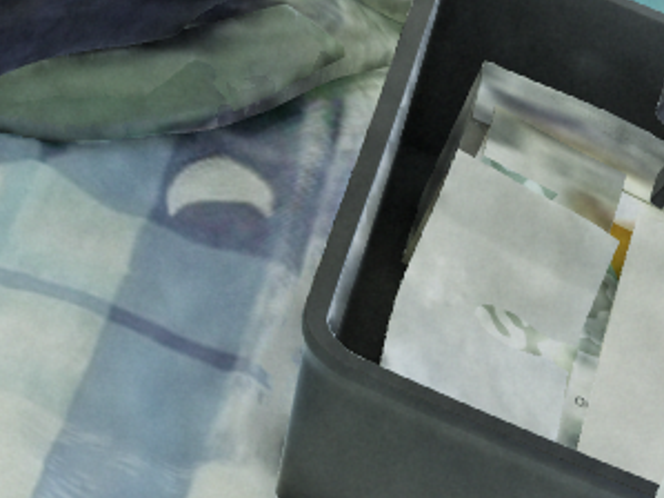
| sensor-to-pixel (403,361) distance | 140 cm |
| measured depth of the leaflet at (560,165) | 153 cm |
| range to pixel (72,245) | 150 cm |
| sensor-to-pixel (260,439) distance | 145 cm |
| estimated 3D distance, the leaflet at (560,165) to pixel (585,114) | 7 cm |
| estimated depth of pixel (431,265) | 145 cm |
